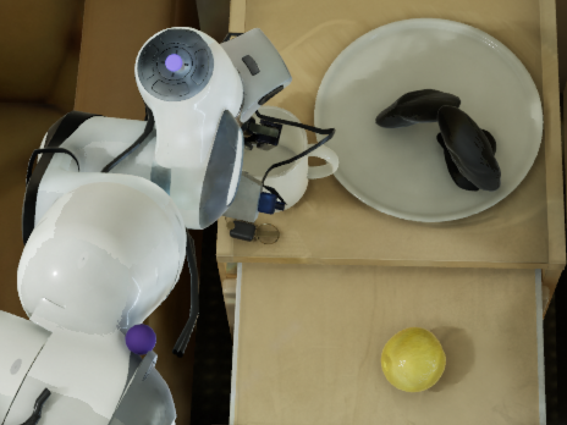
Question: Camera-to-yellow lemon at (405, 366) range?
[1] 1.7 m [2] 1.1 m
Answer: [1] 1.7 m

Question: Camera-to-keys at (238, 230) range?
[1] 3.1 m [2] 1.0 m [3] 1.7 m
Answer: [3] 1.7 m

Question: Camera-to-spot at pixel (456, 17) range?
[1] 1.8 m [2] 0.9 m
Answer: [1] 1.8 m

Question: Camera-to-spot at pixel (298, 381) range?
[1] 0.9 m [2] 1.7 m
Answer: [2] 1.7 m

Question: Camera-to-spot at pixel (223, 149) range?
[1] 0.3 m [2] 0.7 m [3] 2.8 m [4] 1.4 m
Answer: [4] 1.4 m

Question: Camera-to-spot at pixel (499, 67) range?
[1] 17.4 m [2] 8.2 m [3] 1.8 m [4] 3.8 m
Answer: [3] 1.8 m

